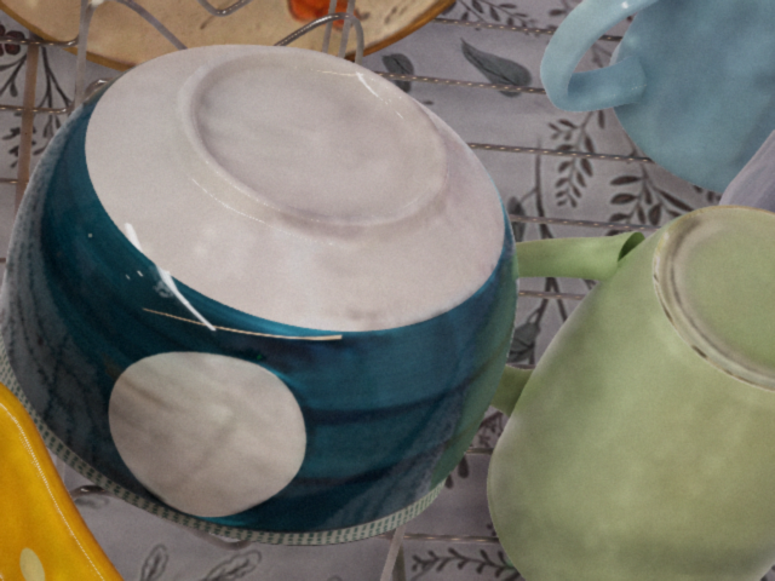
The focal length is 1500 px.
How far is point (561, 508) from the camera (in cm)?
38.2
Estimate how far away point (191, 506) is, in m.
0.304
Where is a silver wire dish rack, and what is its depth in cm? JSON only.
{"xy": [32, 59], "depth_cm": 48.9}
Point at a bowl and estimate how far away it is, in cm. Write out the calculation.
Pixel: (236, 229)
Endpoints: (19, 205), (504, 367)
Size in the image = sqrt((504 - 19)**2 + (367 - 205)**2) = 511 px
Physical size ~ 10.6 cm
Distance = focal length * physical size / size in the image = 1500 * 10.6 / 511 = 31.1 cm
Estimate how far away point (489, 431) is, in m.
0.475
